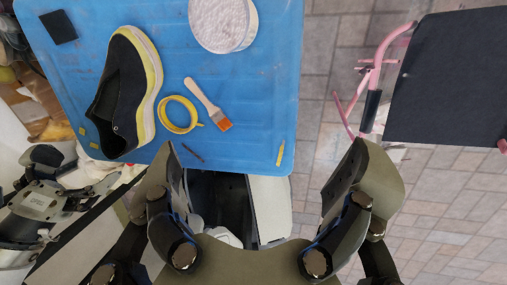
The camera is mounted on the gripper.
Please report the distance between the fingertips and the black sneaker at (133, 117). Answer in a sentence. Right now, the black sneaker at (133, 117) is 33.3 centimeters from the gripper tips.
Is the gripper to the left of the wooden paint brush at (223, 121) in the image? nope
If the gripper moves 50 centimeters in the direction it points, is it still short of the wooden paint brush, or not? nope
I wonder which is closer to the gripper fingertips, the spot at pixel (33, 170) or the yellow masking tape roll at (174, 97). Answer in a sentence. When the spot at pixel (33, 170) and the yellow masking tape roll are compared by distance to the fingertips, the closer is the yellow masking tape roll.
How far ahead of your fingertips is the spot at pixel (159, 113), counting only the way the gripper faces? Answer in a sentence. Along the tool axis, the spot at pixel (159, 113) sits beyond the tool tip by 21.4 centimeters.
How far ahead of the fingertips, in the direction they point, is the spot at pixel (19, 185)? Answer in a sentence. The approach depth from the fingertips to the spot at pixel (19, 185) is about 3.1 centimeters.
